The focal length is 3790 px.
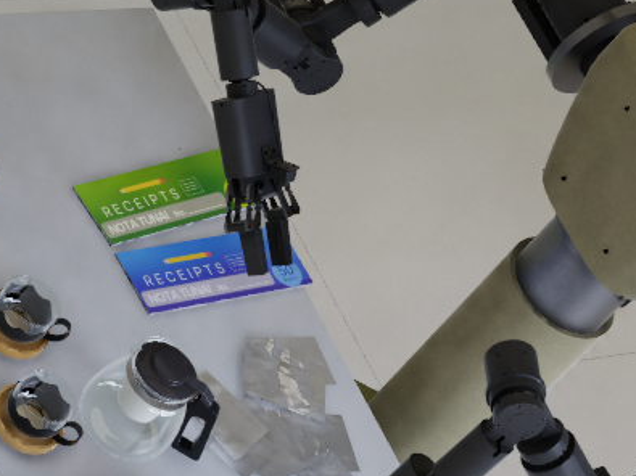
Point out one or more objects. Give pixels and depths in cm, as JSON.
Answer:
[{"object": "glass teapot", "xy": [153, 415], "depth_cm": 442.4}, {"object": "green receipt book", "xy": [160, 205], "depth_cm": 477.8}]

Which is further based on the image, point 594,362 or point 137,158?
point 594,362

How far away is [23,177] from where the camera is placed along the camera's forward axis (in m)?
4.681

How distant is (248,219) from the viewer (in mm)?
4438

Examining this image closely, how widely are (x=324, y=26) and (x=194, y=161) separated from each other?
28.1 centimetres

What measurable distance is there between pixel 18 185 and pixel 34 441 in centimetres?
40.6

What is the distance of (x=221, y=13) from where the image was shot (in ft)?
14.565

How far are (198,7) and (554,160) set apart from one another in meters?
0.487

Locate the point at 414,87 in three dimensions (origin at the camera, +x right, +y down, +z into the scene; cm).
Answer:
(16.4, -25.6, 644.2)

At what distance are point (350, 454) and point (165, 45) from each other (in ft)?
2.109

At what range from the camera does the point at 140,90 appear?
4899 mm

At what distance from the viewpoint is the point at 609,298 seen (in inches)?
183.43

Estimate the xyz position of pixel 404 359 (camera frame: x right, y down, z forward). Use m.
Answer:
(0.138, 0.193, 6.004)

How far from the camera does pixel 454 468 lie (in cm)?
412.2

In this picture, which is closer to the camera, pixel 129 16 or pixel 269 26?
pixel 269 26

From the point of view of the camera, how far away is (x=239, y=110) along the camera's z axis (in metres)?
4.430

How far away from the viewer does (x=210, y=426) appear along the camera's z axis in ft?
14.650

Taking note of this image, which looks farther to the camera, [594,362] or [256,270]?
[594,362]
